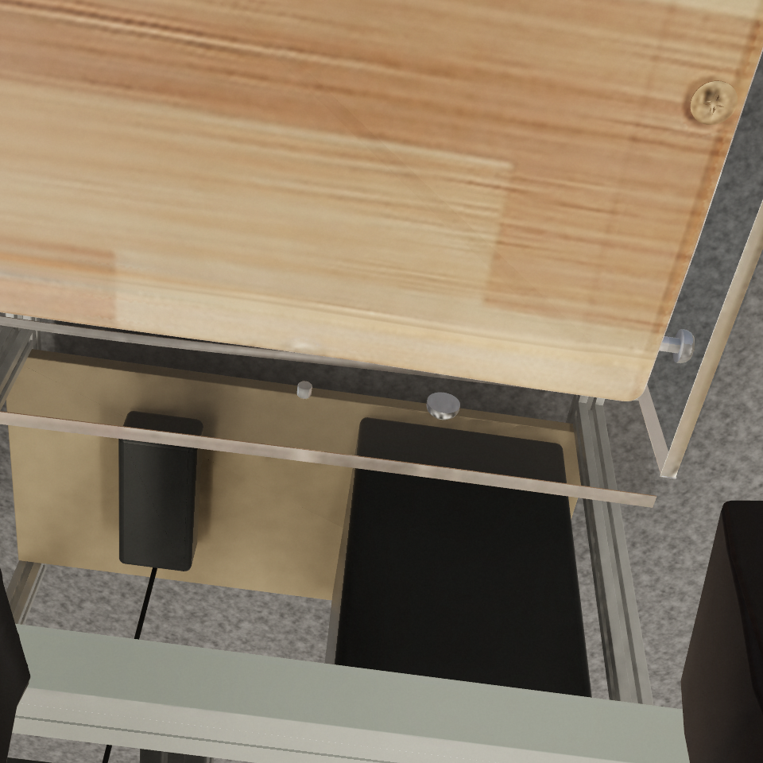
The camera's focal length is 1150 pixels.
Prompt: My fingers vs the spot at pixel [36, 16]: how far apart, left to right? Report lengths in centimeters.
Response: Left 5.5 cm.

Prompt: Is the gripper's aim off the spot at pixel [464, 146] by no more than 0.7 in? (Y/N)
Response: N.

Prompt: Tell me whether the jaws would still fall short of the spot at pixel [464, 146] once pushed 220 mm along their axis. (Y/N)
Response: N.

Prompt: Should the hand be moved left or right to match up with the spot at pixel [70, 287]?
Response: Left.

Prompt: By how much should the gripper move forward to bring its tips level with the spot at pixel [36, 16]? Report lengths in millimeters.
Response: 121 mm.

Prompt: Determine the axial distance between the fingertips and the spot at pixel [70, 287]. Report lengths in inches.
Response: 4.7 in.

